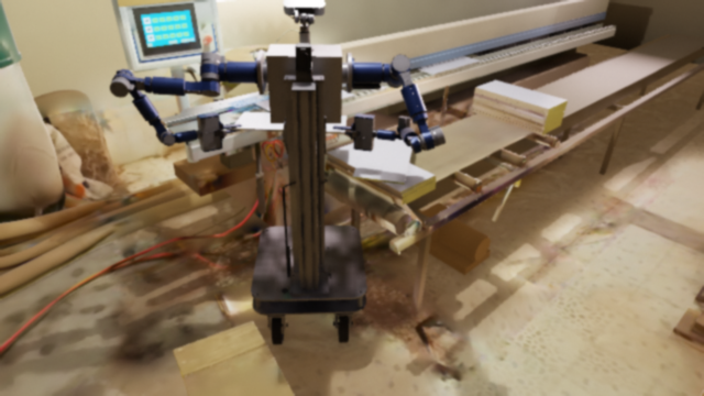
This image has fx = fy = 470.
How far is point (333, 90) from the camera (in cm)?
180.4
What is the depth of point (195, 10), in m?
2.210
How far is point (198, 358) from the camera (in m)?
1.860
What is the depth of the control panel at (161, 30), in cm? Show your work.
True size ≈ 45.5 cm
Opposite edges: (120, 37), (219, 21)
Size in the image = √((219 - 120)² + (37 - 21)²) = 100 px
Depth = focal length × true size / size in the image = 470 × 45.5 / 100 = 213.8 cm
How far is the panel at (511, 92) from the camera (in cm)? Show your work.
True size ≈ 51.1 cm
Opposite edges: (481, 84), (560, 106)
Size in the image = √((560 - 481)² + (106 - 84)²) = 82 px
Depth = focal length × true size / size in the image = 470 × 51.1 / 82 = 292.9 cm
